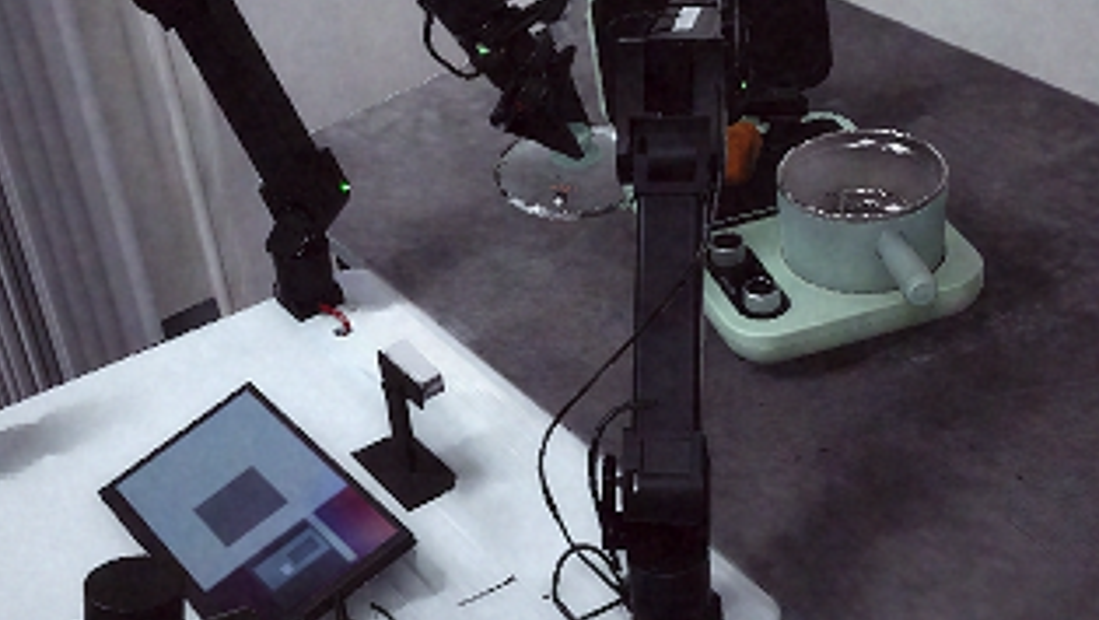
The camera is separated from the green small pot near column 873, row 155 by 1.80 m.
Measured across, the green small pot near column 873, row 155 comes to 0.15 m.
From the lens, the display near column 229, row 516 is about 1.58 m away.
